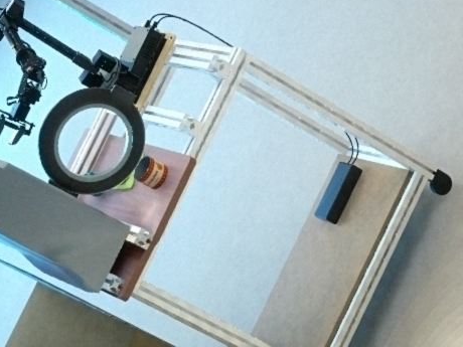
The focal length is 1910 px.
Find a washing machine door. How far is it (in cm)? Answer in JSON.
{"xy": [87, 144], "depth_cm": 434.4}
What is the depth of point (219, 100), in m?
4.478
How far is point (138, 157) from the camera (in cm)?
437.7
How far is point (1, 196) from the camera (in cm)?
424.6
